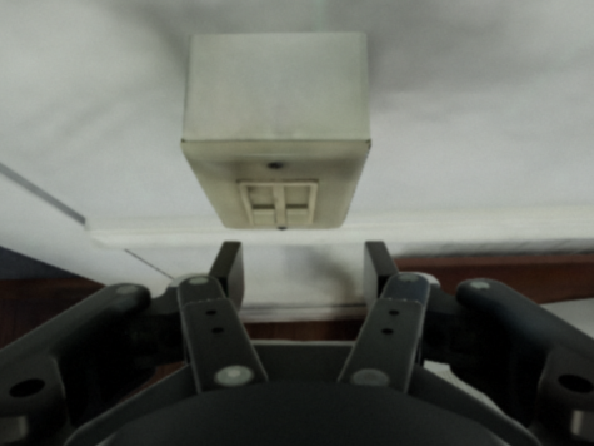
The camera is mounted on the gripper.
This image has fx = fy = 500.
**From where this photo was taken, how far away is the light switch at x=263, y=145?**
0.182 meters

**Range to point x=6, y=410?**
0.089 meters

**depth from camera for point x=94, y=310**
0.124 meters

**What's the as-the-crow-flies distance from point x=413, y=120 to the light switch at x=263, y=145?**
0.117 meters

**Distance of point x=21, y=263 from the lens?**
1.366 meters

